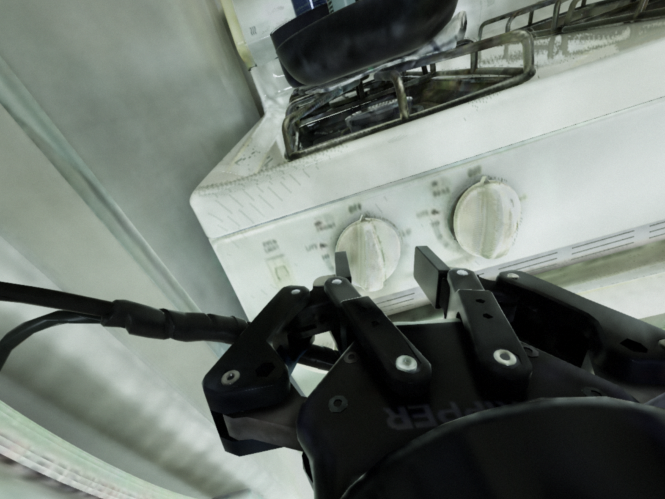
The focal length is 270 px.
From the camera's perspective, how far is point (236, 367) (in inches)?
3.02

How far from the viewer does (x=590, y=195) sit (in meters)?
0.211

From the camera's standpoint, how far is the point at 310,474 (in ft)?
0.213

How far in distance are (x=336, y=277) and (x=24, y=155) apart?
0.523ft

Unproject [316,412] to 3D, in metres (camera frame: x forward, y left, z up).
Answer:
(0.065, 0.004, -0.040)

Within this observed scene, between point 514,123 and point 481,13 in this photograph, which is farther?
point 481,13

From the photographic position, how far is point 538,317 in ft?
0.366

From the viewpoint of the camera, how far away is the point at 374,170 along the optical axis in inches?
7.81

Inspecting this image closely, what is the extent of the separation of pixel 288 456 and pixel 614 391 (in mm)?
336

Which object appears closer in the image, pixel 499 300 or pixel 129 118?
pixel 499 300

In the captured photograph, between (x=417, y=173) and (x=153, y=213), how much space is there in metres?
0.202

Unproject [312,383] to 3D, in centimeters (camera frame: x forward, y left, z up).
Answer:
(29.2, 2.3, -14.9)

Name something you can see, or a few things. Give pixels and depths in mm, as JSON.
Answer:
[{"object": "burner knob", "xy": [368, 244], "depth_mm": 183}, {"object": "white cloth", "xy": [435, 43], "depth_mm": 276}, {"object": "grate", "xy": [315, 103], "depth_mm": 252}]

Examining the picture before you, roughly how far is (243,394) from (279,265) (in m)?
0.154

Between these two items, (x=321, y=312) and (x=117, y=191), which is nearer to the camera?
(x=321, y=312)

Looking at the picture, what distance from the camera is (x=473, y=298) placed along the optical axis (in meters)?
0.095

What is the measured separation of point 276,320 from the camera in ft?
0.316

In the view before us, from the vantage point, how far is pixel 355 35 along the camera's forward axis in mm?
251
